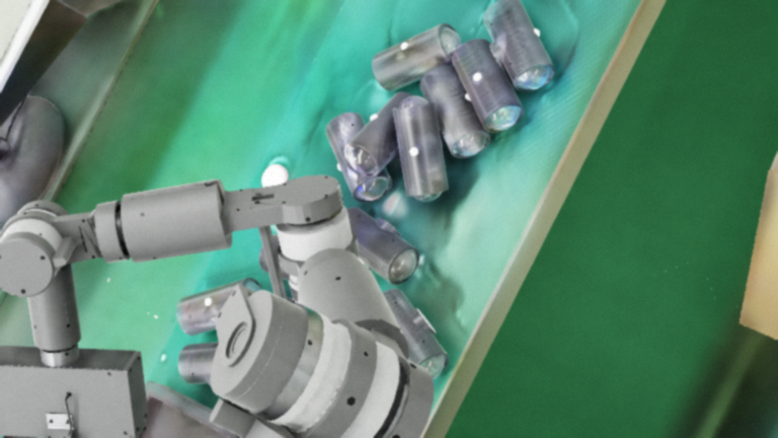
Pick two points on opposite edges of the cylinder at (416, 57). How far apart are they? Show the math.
Actual size ≈ 11.4 cm
Opposite edges: (375, 77), (460, 38)
Apparent size = √((460 - 375)² + (77 - 38)²) = 94 px
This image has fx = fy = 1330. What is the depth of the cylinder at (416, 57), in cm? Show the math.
Depth = focal length × actual size / apparent size = 1330 × 11.4 / 94 = 161.3 cm
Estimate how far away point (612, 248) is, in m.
2.21
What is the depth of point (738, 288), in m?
2.07
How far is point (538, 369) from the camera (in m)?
2.21
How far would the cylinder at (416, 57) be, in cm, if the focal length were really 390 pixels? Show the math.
Depth = focal length × actual size / apparent size = 390 × 11.4 / 94 = 47.3 cm
